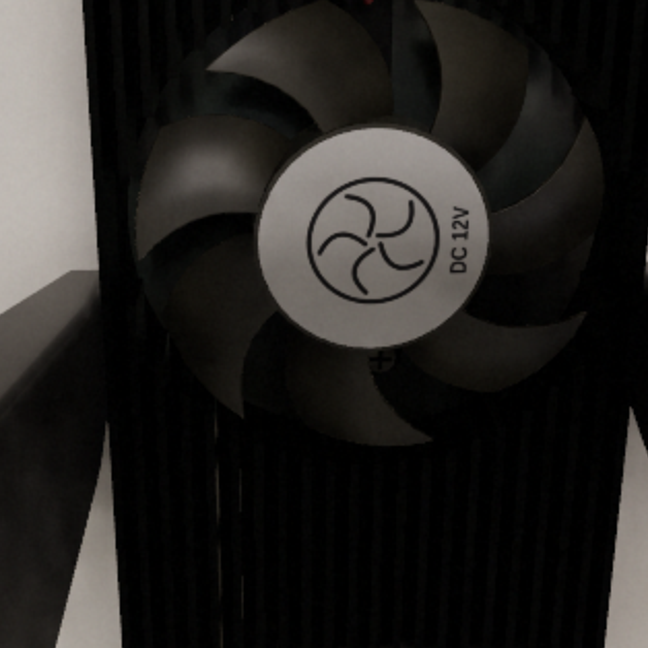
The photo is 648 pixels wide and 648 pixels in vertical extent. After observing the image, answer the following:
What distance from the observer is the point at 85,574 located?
14.4 centimetres

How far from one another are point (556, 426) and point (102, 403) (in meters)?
0.050

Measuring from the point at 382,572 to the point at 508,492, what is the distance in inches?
0.80

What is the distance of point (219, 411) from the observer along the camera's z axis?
0.387ft

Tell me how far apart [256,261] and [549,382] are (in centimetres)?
3.4

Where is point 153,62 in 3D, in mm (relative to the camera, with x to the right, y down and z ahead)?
(-17, -26, 97)

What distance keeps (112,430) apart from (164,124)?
3.3 centimetres

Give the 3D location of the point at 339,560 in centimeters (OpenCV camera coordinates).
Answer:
(0.2, 2.9, 12.7)

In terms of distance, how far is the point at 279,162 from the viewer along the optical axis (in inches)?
3.97

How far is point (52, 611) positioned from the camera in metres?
0.089

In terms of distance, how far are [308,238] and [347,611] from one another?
4.5 cm

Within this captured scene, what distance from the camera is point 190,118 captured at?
0.329 ft

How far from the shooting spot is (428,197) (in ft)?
0.330

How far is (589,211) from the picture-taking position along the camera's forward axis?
0.105m

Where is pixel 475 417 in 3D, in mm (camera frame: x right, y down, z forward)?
(17, 11, 121)

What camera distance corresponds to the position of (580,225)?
0.106 meters

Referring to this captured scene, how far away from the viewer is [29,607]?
0.083m
